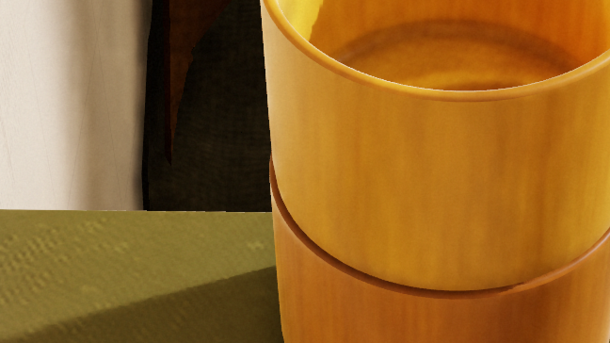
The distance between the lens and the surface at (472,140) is 40.5 cm.
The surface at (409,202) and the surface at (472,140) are 2.2 cm apart.
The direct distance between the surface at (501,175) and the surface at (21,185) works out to 23.2 cm.
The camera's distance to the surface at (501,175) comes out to 41.2 cm.
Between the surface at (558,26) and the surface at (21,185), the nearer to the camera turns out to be the surface at (558,26).
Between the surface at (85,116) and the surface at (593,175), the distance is 33.0 cm.
